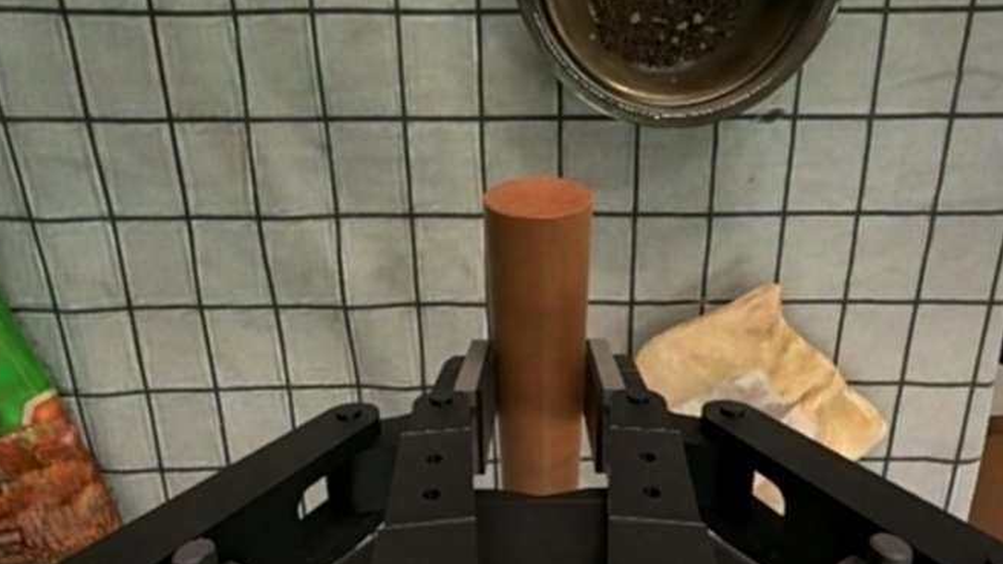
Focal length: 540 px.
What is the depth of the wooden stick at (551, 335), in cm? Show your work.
Physical size: about 2.4 cm
Edge pixels: (491, 335), (586, 335)
Size in the image = 586 - 491 = 95 px
Distance = focal length * physical size / size in the image = 540 * 2.4 / 95 = 13.6 cm
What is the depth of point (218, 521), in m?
0.08
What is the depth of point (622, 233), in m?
0.28
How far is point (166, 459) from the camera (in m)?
0.30
